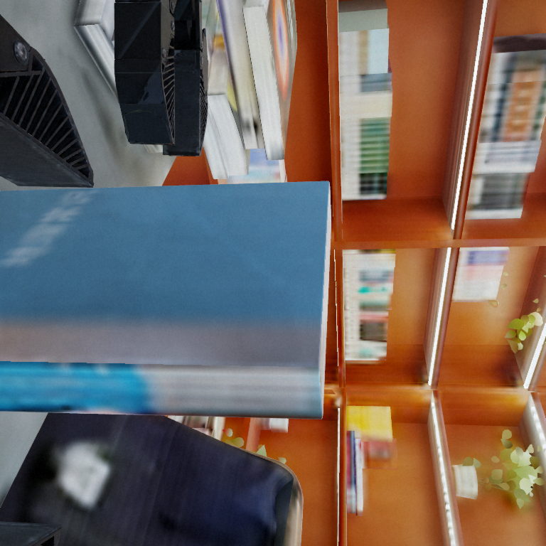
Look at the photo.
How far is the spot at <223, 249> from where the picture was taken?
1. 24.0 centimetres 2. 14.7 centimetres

1.

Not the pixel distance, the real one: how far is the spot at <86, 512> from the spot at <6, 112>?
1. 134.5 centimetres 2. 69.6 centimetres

2.

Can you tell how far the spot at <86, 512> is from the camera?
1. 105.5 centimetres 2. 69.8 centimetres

2.

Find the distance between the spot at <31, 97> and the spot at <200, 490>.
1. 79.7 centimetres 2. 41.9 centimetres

1.

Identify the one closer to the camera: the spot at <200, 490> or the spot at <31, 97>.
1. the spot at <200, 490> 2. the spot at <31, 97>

2.

